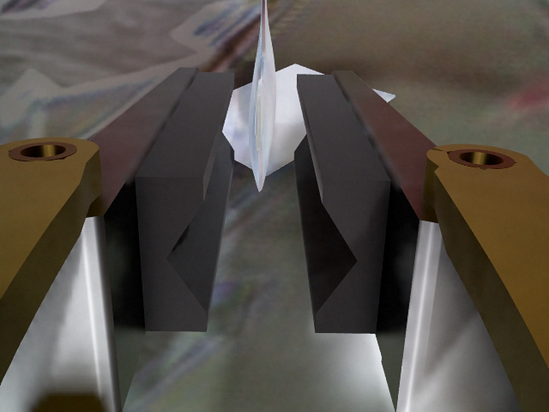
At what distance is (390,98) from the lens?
15.1 cm

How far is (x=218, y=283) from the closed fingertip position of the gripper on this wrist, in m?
0.04

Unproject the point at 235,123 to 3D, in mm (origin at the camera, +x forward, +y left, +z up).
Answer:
(150, 10, 20)

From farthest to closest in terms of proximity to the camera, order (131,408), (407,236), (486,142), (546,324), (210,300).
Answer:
1. (486,142)
2. (131,408)
3. (210,300)
4. (407,236)
5. (546,324)

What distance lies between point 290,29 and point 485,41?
5.2cm

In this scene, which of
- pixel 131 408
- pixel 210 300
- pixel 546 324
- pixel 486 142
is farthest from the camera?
pixel 486 142

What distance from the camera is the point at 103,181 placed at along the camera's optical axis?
62 millimetres

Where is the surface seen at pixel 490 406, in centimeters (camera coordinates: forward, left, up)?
(6.1, -2.2, -2.0)

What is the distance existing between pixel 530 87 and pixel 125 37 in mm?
106

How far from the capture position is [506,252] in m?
0.04

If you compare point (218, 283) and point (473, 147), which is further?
point (218, 283)

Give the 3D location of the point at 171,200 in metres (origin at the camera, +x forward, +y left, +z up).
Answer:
(0.068, 0.012, 0.001)

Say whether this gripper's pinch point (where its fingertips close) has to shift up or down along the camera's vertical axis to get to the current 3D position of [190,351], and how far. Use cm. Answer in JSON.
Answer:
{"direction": "down", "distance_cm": 5.0}

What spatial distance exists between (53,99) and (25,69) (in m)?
0.01

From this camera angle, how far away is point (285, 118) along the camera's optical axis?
0.495 ft

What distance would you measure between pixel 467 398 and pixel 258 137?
0.06 meters

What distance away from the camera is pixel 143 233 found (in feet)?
0.23

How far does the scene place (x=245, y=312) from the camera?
0.451 feet

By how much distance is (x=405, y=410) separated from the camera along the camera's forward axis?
0.06 meters

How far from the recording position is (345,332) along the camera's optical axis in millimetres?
75

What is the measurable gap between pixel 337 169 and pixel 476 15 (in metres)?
0.11

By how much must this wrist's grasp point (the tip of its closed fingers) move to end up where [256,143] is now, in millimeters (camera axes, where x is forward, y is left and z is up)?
(-21, 1, -7)

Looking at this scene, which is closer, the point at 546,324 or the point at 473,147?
the point at 546,324

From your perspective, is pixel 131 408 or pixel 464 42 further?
pixel 464 42

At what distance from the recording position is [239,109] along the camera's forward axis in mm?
151

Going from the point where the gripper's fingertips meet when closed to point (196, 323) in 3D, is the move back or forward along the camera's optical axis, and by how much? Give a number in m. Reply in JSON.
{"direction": "back", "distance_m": 0.057}

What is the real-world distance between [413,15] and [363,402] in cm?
10.1
